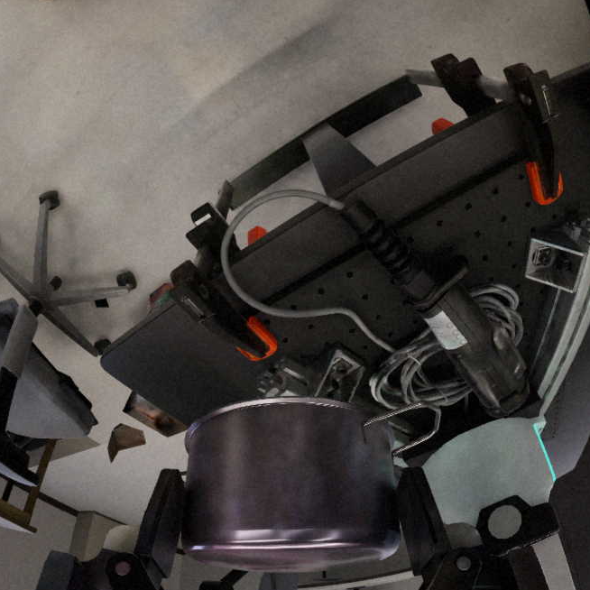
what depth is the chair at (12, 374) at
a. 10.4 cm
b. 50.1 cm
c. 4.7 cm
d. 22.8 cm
b
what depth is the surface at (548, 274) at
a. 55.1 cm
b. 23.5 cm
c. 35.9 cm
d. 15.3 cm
b
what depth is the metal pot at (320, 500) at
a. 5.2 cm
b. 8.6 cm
b
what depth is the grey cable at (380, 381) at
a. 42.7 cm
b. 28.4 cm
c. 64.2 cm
b
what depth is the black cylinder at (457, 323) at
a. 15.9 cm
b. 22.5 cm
b
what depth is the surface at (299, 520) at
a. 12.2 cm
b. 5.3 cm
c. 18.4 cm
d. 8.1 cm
d
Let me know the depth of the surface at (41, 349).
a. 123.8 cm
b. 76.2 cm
a
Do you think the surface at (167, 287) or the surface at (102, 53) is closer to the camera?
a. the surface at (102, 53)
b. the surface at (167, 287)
a
